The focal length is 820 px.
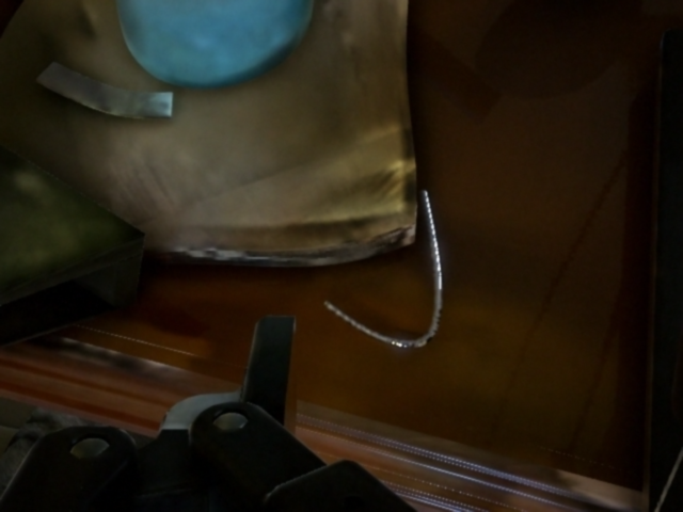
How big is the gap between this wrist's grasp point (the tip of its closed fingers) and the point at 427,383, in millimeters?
68

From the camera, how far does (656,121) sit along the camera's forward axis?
0.250m

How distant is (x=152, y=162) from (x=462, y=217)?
9.8 centimetres

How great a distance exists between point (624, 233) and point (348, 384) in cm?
9.6

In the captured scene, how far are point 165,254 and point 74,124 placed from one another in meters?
0.059

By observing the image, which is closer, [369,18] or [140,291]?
[140,291]

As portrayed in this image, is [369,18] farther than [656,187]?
Yes

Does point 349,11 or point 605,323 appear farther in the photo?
point 349,11

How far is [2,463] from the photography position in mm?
533

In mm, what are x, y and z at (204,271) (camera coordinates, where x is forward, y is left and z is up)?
(254, 42, -5)

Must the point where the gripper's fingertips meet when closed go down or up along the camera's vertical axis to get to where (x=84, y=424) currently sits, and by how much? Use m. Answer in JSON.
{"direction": "down", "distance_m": 0.096}

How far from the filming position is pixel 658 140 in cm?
24.2

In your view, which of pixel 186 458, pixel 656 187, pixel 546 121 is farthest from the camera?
pixel 546 121

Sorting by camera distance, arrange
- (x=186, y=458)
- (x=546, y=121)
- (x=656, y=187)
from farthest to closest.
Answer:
(x=546, y=121)
(x=656, y=187)
(x=186, y=458)

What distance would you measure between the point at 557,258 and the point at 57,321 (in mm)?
151

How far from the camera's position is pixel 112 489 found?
104 mm

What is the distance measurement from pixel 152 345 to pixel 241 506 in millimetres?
150

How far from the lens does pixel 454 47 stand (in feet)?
0.927

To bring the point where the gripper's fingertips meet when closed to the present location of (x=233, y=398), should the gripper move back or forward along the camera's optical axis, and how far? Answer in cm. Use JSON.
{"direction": "back", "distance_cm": 3.8}

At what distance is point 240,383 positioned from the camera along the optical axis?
0.787ft

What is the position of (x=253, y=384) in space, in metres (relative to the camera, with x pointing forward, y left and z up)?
(0.132, 0.014, -0.021)

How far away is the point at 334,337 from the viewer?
0.799 feet

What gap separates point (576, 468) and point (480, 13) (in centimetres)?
15.7

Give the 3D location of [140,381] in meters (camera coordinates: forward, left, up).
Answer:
(0.245, 0.060, -0.037)

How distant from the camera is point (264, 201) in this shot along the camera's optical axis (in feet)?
0.805

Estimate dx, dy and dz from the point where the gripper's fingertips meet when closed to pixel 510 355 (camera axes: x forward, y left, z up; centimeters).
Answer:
(6.7, -2.0, -1.2)

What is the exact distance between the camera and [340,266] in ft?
0.827
